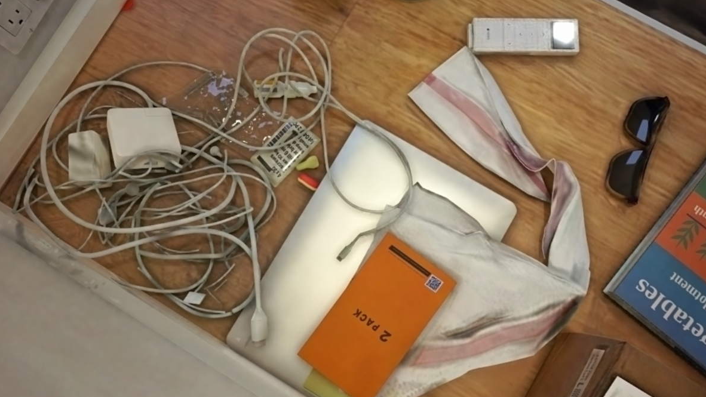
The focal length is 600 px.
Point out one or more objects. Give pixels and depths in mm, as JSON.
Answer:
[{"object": "dark sunglasses", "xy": [647, 116], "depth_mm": 716}, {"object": "white remote control", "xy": [509, 40], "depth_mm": 734}, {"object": "orange small box", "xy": [386, 291], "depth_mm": 664}]

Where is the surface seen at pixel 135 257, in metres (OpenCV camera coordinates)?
(-0.259, 0.071, 0.706)

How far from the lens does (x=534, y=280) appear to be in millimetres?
661

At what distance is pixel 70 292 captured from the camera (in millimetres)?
591

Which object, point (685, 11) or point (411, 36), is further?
point (685, 11)

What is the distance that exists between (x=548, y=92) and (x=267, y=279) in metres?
0.410

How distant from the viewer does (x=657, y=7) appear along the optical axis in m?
1.548

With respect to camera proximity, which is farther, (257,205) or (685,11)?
(685,11)

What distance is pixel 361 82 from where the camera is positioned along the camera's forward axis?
741 millimetres

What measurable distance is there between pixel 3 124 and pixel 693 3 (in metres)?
1.598

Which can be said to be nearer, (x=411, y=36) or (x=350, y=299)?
(x=350, y=299)

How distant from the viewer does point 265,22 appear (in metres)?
0.754

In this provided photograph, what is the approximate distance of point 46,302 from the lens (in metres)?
0.512

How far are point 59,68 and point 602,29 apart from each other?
66.5 centimetres

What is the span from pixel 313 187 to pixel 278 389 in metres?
0.233

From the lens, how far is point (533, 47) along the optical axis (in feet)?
2.404

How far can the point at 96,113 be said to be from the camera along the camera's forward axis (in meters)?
0.735

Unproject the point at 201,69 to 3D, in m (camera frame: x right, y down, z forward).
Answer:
(-0.189, -0.161, 0.741)
